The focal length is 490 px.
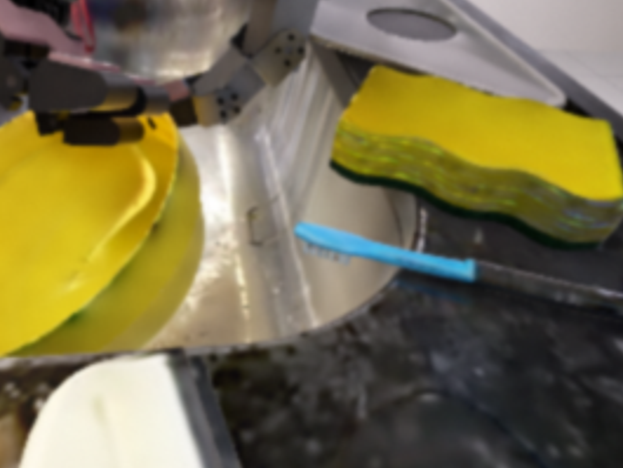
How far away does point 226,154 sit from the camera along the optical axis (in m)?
0.491

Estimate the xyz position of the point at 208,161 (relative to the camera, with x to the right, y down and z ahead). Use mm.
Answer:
(-107, -78, 479)

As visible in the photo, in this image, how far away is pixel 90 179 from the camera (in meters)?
0.298

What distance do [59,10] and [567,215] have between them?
0.258 m

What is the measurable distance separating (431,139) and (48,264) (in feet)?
0.763

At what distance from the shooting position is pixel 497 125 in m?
0.212

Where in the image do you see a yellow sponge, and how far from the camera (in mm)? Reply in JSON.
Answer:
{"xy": [518, 182], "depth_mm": 192}

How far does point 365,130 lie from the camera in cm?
19.4

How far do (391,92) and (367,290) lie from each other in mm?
101

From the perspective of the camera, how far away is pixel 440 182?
197 millimetres

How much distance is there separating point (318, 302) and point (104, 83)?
212 mm

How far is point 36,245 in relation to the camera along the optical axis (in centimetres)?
29.0

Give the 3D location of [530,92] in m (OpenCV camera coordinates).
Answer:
(0.119, -0.082, 0.282)

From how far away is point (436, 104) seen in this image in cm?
21.9

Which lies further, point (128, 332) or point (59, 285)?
point (59, 285)

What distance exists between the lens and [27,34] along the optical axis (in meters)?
0.172
